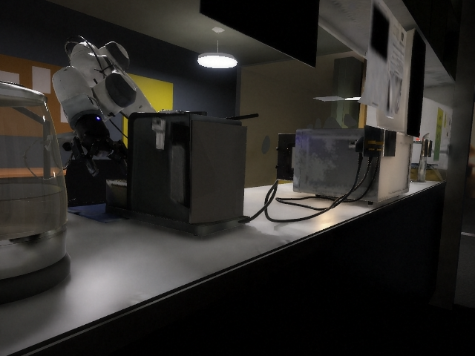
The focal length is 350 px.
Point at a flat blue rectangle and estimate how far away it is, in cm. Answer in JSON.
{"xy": [104, 216], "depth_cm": 78.2}
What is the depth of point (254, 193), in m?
1.318
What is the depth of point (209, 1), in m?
0.416
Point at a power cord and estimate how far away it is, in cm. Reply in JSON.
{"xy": [275, 183], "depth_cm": 77.9}
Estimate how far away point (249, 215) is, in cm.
89.7
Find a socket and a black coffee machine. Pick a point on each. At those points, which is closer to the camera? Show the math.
Socket: pixel (372, 133), depth ≈ 97.0 cm
Black coffee machine: pixel (200, 189), depth ≈ 67.1 cm
Comparison: 67.1 < 97.0
Answer: black coffee machine
